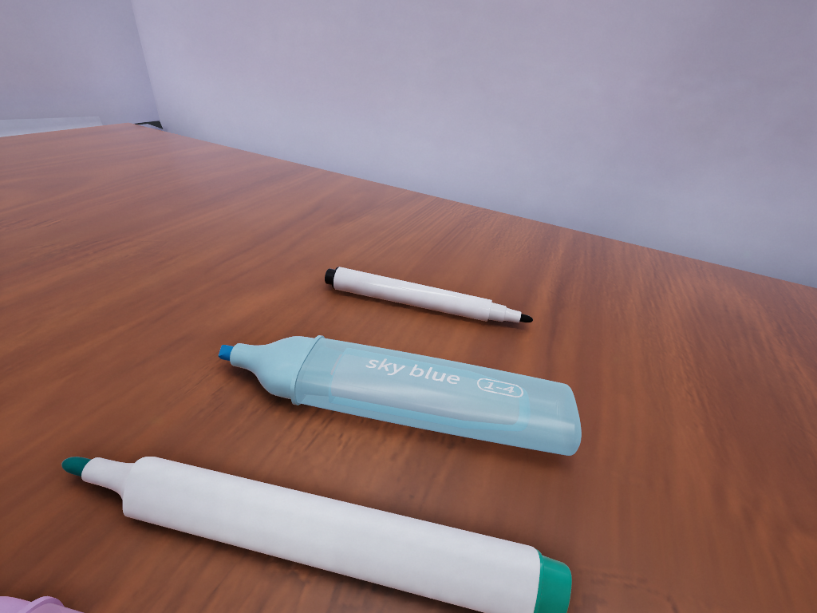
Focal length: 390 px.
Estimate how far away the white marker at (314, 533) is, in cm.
8.2
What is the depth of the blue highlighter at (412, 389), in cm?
11.3
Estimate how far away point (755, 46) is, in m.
0.231
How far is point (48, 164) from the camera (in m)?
0.275
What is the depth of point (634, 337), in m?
0.163
